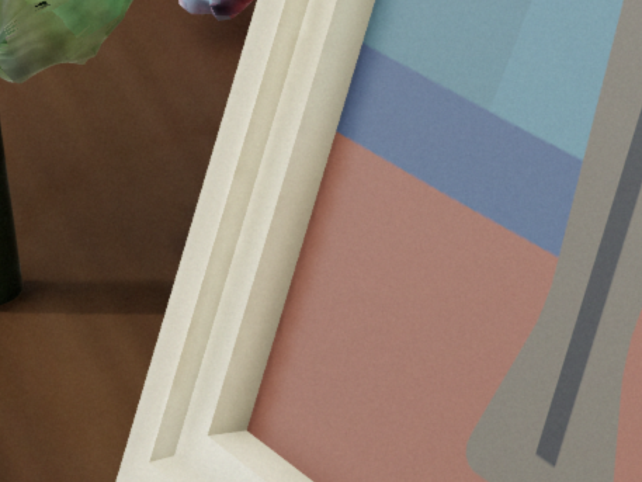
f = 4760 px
camera depth of the spot at pixel (607, 108) ... 0.508 meters
depth of the spot at pixel (426, 83) ... 0.539 meters
distance camera to the spot at pixel (349, 420) ... 0.542 meters
camera depth of the spot at pixel (608, 288) ... 0.503 meters
range the spot at pixel (315, 228) to the spot at pixel (607, 108) ... 0.058 meters
the spot at pixel (315, 228) observed depth ... 0.554 meters
